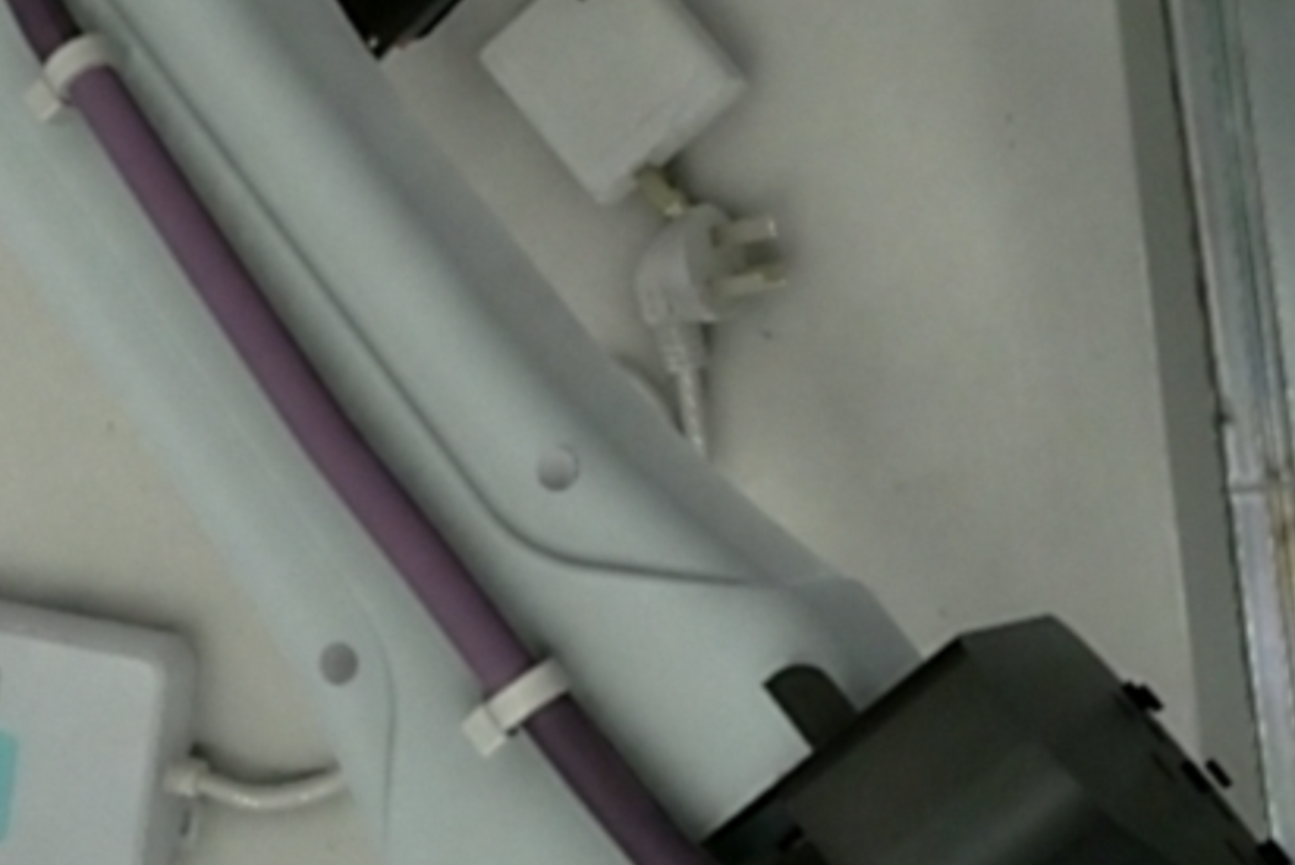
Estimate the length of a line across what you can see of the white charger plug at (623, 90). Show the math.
Real size ≈ 5.5 cm
Opposite edges: (554, 150), (700, 26)
Size in pixels = √((700 - 554)² + (150 - 26)²) = 192 px
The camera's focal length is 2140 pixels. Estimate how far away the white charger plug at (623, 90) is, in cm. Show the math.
Distance from the camera = focal length × real size / size in pixels = 2140 × 5.5 / 192 = 61.3 cm
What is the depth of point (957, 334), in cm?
62.3
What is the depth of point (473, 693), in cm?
24.7
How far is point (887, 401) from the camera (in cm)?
62.7
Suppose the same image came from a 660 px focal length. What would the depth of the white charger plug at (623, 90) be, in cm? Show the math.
Distance from the camera = focal length × real size / size in pixels = 660 × 5.5 / 192 = 18.9 cm
